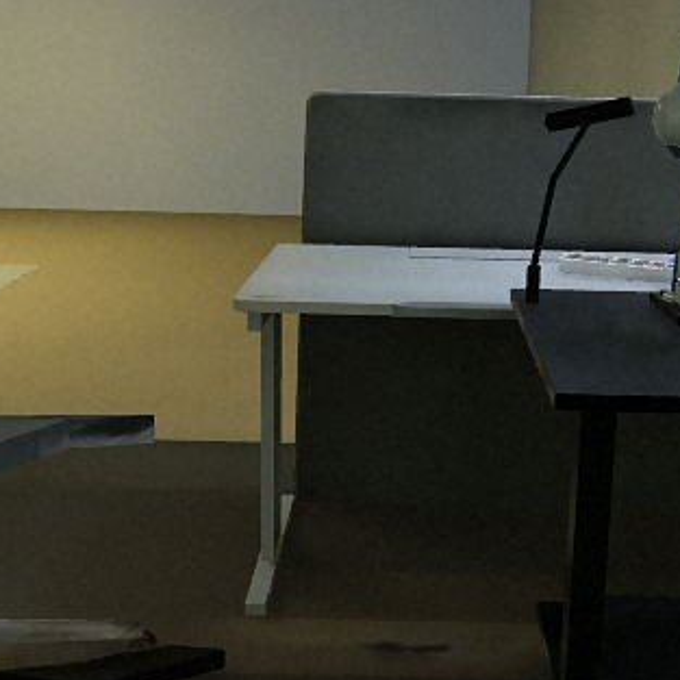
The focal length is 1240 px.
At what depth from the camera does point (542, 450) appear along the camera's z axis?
3.380 meters

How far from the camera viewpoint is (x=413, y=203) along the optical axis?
3.246 metres

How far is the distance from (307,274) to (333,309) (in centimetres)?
32.0

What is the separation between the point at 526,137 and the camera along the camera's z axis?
3.190 m

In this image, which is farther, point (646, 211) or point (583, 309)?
point (646, 211)

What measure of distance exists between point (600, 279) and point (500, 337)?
0.512 m

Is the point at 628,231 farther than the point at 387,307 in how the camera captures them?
Yes

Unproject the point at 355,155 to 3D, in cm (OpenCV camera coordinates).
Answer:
(4.0, -47.9, 322.6)

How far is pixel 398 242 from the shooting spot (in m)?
3.271

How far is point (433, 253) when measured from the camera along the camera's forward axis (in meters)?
3.181

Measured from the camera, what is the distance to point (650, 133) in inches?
124.78

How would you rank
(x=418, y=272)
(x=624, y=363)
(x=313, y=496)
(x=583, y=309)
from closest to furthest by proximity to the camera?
(x=624, y=363), (x=583, y=309), (x=418, y=272), (x=313, y=496)

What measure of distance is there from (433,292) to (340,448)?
0.870 meters

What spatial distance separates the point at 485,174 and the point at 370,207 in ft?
1.025

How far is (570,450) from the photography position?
3375 millimetres

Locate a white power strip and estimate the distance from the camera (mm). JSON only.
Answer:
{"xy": [592, 266], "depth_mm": 2880}

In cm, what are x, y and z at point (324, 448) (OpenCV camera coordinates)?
(-4.1, 29.8, 341.3)

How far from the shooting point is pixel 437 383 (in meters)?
3.353
